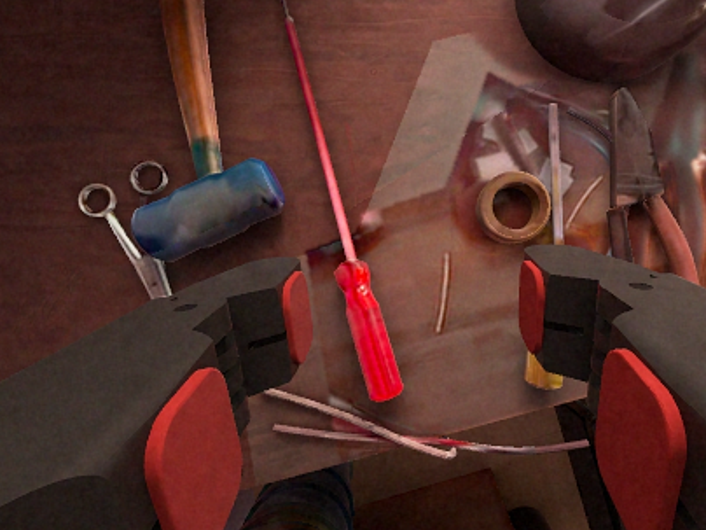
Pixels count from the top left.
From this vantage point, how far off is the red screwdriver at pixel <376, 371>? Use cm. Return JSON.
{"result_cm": 22.7}
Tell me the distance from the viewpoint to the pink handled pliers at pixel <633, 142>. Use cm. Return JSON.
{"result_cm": 21.6}
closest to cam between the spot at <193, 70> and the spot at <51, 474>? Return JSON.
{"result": "spot at <51, 474>"}
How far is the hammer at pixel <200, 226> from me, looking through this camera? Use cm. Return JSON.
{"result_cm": 24.6}
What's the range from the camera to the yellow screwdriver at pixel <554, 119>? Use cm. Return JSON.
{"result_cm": 22.8}
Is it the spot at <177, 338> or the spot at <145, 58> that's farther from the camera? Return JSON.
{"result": "spot at <145, 58>"}
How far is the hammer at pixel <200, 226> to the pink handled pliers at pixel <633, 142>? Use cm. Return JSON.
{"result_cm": 30.6}
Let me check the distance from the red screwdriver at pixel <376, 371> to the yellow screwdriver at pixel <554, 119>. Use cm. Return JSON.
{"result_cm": 21.9}
